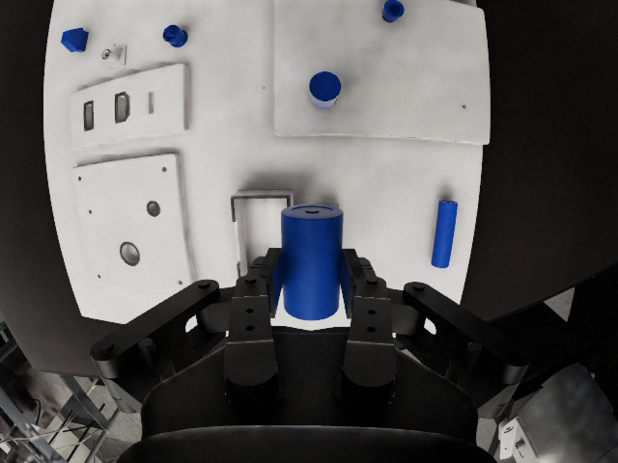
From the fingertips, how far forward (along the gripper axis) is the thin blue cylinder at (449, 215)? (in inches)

1.7 in

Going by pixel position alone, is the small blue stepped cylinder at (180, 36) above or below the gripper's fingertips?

above

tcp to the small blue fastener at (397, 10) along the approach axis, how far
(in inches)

1.3 in

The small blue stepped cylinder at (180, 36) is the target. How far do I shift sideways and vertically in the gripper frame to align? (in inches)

3.6 in left, 5.8 in up

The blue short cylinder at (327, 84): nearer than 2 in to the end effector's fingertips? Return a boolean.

false

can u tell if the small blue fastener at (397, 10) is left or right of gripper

right

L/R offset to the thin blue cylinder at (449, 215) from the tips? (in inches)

3.8 in right

